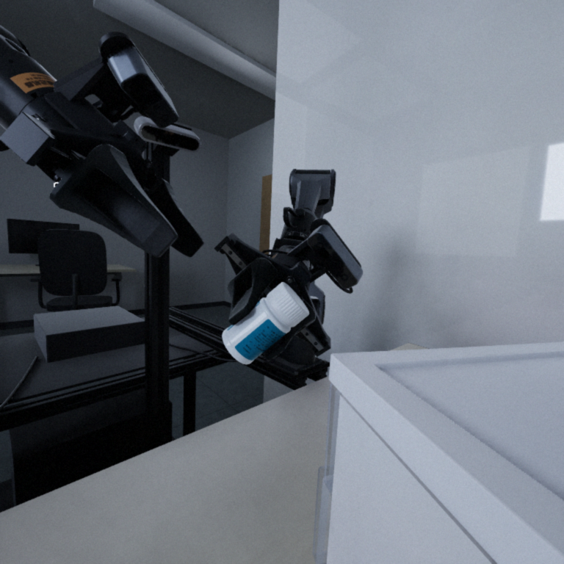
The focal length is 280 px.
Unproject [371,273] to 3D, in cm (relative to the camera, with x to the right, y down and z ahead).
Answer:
(34.1, -3.2, 107.6)

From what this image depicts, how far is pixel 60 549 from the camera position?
0.897 feet

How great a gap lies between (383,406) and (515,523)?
57 mm

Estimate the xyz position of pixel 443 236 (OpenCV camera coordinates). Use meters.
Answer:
(0.504, -0.143, 0.880)

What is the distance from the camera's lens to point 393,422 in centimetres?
12.2

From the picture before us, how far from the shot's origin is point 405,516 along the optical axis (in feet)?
0.368

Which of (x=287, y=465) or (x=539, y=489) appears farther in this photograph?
(x=287, y=465)

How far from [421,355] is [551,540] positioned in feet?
0.416

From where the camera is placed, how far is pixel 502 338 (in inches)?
30.60

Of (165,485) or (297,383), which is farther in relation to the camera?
(297,383)

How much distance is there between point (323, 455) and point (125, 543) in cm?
25.6

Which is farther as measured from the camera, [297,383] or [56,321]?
[56,321]

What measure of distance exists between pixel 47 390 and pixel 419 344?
3.311 ft

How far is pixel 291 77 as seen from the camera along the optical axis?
4.449ft

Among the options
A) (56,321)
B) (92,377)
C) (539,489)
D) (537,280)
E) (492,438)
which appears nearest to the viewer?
(539,489)

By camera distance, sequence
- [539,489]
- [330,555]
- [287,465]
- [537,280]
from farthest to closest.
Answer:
[537,280]
[287,465]
[330,555]
[539,489]

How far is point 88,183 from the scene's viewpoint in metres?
0.188

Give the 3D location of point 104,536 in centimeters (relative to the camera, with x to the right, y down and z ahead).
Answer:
(-18.1, 26.0, 28.8)

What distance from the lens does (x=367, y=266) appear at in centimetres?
108.7

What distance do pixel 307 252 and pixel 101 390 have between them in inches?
21.66

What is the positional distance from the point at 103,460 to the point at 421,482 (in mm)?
983

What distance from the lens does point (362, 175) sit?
108.6 centimetres

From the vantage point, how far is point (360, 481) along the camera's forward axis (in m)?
0.145
